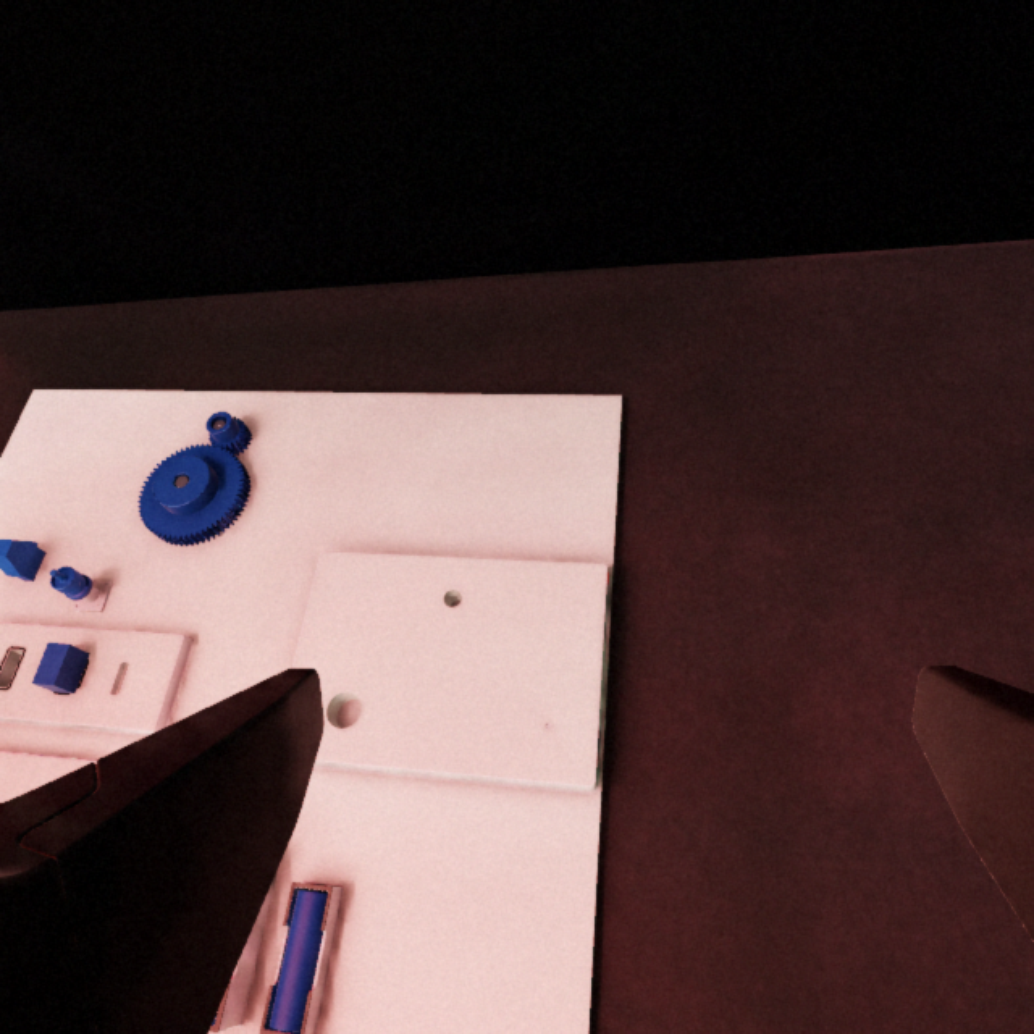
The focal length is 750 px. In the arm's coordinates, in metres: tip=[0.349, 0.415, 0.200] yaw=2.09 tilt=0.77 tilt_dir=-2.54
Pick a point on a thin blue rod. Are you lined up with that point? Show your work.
Thin blue rod: pixel (286, 1012)
Spot straight below the gripper: (619, 839)
Offset right in the image: about -0.135 m
Offset up in the image: about -0.065 m
Image right, in the arm's axes = (cos(yaw), sin(yaw)) = (cos(2.09), sin(2.09)) = (-0.496, 0.868)
Image up, in the arm's axes = (-sin(yaw), cos(yaw)) = (-0.868, -0.496)
Move = offset right * image right + offset up * image up = -0.135 * (-0.496, 0.868) + (-0.065) * (-0.868, -0.496) = (0.123, -0.085) m
Target = tip + move = (0.349, 0.415) + (0.123, -0.085) = (0.472, 0.330) m
Length of the move = sqrt(0.123^2 + (-0.085)^2) = 0.150 m
Lined up (within 0.02 m)? 0.150 >= 0.02, so no
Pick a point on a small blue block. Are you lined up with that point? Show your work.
Small blue block: pixel (28, 554)
Spot straight below the gripper: (619, 839)
Offset right in the image: about -0.318 m
Offset up in the image: about 0.145 m
Image right, in the arm's axes = (cos(yaw), sin(yaw)) = (cos(2.09), sin(2.09)) = (-0.496, 0.868)
Image up, in the arm's axes = (-sin(yaw), cos(yaw)) = (-0.868, -0.496)
Move = offset right * image right + offset up * image up = -0.318 * (-0.496, 0.868) + 0.145 * (-0.868, -0.496) = (0.032, -0.348) m
Target = tip + move = (0.349, 0.415) + (0.032, -0.348) = (0.381, 0.067) m
Length of the move = sqrt(0.032^2 + (-0.348)^2) = 0.349 m
Lined up (within 0.02 m)? 0.349 >= 0.02, so no
